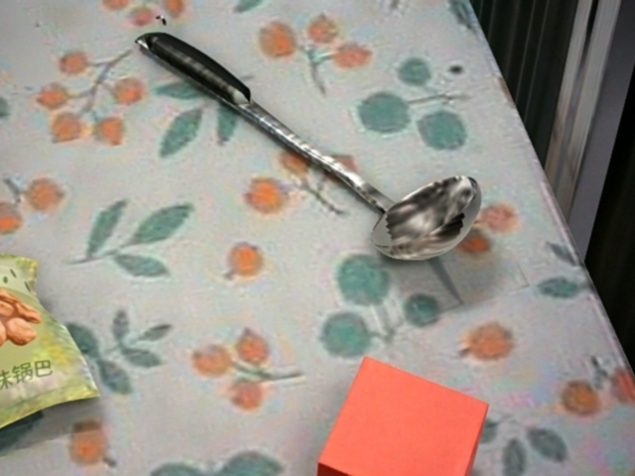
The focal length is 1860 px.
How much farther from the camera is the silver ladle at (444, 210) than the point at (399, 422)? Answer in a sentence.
Relative to the point at (399, 422), the silver ladle at (444, 210) is further back by 5.9 inches.

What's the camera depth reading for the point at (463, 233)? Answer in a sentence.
From the viewpoint of this photo, the point at (463, 233) is 42.4 inches away.

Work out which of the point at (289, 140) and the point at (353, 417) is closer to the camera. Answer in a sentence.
Looking at the point at (289, 140) and the point at (353, 417), what sits nearer the lens is the point at (353, 417).

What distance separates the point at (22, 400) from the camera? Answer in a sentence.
The picture puts the point at (22, 400) at a depth of 40.4 inches.

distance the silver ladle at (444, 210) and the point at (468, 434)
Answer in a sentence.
The silver ladle at (444, 210) and the point at (468, 434) are 7.6 inches apart.

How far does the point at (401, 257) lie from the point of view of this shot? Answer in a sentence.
Along the camera's viewing axis, the point at (401, 257) is 42.5 inches out.

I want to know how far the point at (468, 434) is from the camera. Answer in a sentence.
In camera coordinates, the point at (468, 434) has a depth of 38.2 inches.

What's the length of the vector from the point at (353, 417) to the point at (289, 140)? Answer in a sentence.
The real-world distance between the point at (353, 417) and the point at (289, 140) is approximately 9.2 inches.

